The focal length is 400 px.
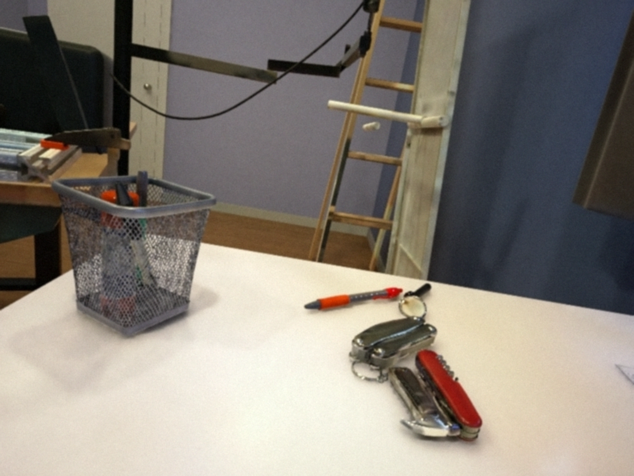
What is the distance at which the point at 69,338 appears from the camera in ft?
1.00

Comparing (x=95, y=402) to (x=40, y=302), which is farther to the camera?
(x=40, y=302)

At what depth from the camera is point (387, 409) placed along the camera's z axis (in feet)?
0.94

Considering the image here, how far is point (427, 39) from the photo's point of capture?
4.304ft

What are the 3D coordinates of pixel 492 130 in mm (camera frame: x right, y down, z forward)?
(554, -340, 1263)

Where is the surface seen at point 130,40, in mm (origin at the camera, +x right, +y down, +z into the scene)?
(-427, -449, 913)

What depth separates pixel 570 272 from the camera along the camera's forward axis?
78.3cm

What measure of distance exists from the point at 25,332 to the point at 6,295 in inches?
70.04

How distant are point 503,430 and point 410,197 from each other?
3.620 ft

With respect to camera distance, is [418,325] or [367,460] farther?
[418,325]

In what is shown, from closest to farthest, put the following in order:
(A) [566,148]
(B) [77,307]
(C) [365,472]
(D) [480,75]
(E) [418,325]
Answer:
(C) [365,472] → (B) [77,307] → (E) [418,325] → (A) [566,148] → (D) [480,75]

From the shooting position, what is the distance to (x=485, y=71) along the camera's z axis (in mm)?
1400

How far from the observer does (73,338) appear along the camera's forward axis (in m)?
0.31

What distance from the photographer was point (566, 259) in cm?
80.2

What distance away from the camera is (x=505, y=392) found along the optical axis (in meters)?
0.33

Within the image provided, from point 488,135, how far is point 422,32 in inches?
16.34

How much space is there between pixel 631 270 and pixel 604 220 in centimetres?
11.5
